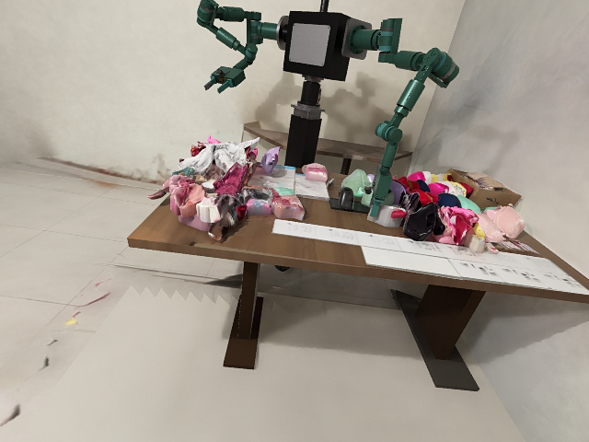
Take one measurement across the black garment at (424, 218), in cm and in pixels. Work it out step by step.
Real size ≈ 13.2 cm
Opposite edges: (403, 226), (438, 214)
Apparent size = sqrt((438 - 403)^2 + (226 - 214)^2) = 37 px
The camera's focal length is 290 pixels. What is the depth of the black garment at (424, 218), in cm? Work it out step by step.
Distance from the camera = focal length * real size / apparent size = 290 * 13.2 / 37 = 103.5 cm
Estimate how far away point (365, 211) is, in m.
1.244
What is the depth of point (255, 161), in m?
1.409
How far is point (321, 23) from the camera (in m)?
1.433
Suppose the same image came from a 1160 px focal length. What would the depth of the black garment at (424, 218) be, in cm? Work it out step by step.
Distance from the camera = focal length * real size / apparent size = 1160 * 13.2 / 37 = 413.8 cm
